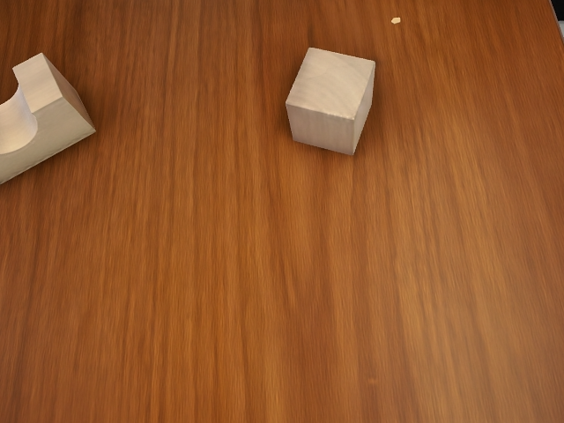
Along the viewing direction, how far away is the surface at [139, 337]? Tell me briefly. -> Estimated at 181 millimetres.
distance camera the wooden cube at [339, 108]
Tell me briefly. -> Maybe 172 millimetres.
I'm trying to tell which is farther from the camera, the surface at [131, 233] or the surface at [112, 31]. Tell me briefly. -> Probably the surface at [112, 31].
